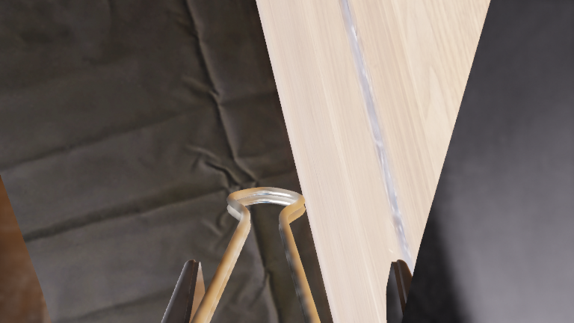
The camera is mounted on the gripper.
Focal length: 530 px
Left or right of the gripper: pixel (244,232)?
Left

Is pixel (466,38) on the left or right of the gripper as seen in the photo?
Right

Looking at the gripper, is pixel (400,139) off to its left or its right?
Right

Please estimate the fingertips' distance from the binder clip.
30 millimetres

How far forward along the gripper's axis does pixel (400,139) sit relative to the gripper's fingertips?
245 millimetres

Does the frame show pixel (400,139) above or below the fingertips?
Above

